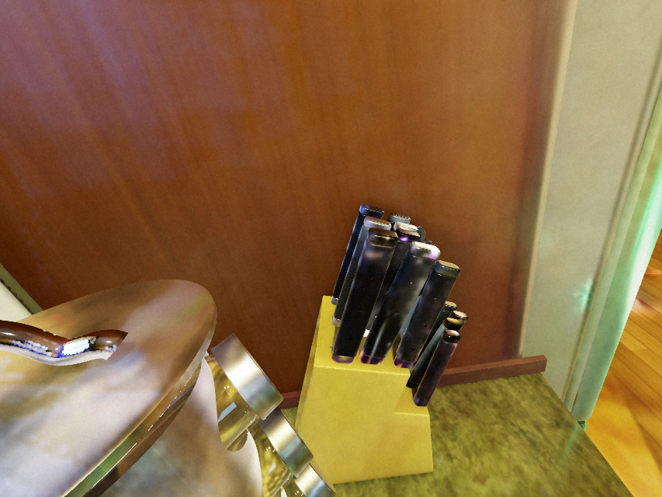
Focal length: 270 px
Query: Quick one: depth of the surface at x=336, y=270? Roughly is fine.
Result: 33 cm.
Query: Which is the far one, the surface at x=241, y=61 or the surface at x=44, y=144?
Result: The surface at x=44, y=144.
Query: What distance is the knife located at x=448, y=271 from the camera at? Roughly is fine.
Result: 19 cm.
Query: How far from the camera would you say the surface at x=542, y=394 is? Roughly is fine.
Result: 37 cm.
